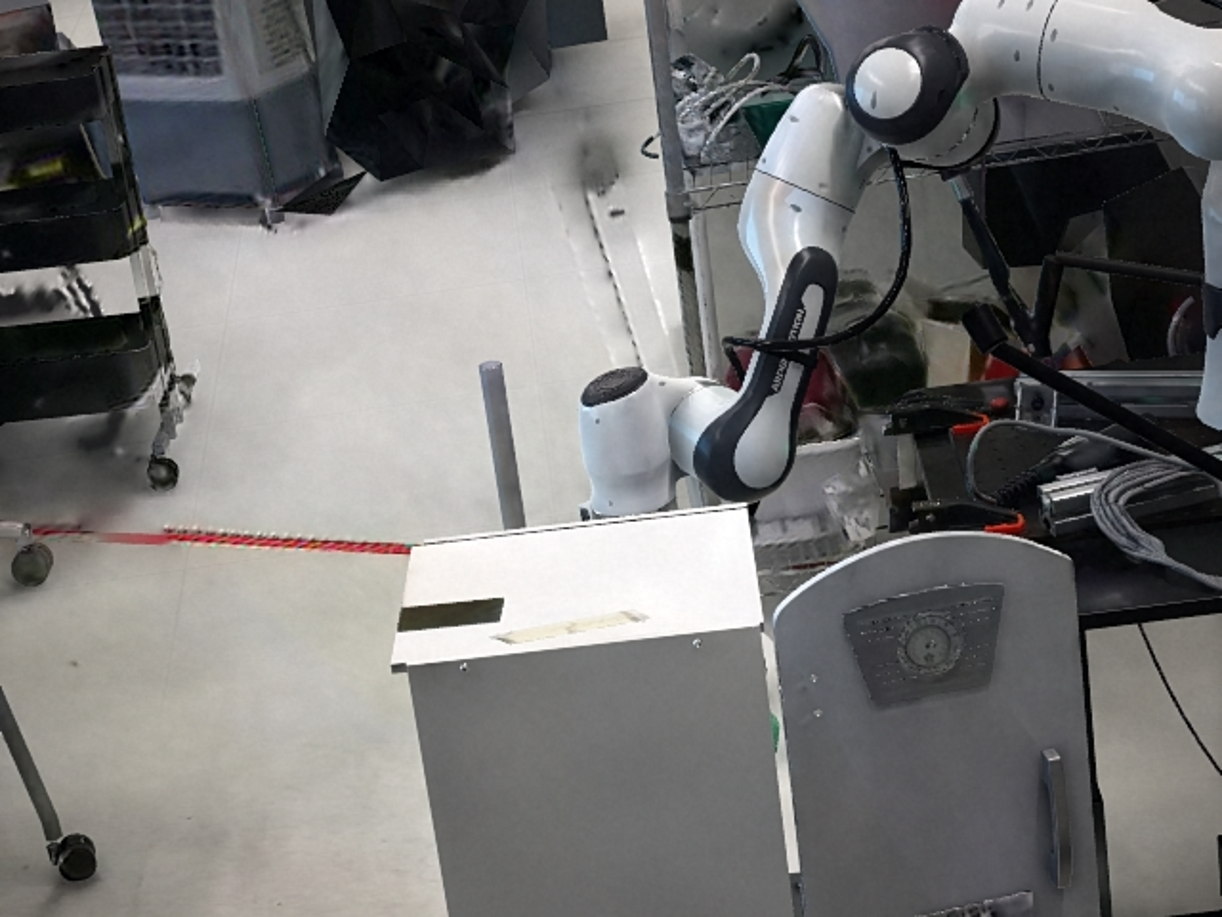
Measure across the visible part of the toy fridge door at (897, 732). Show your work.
Real size ~ 25.6 cm
Opposite edges: (787, 741), (1085, 719)
Size in the image = sqrt((1085 - 787)**2 + (741 - 719)**2) = 299 px
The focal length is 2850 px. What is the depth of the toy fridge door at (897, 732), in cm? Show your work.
Depth = focal length * real size / size in the image = 2850 * 25.6 / 299 = 244.0 cm
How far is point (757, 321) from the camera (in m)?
4.688
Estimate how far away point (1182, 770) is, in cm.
365.5
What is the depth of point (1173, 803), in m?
3.584
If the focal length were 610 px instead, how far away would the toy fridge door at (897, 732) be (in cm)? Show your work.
Depth = focal length * real size / size in the image = 610 * 25.6 / 299 = 52.2 cm
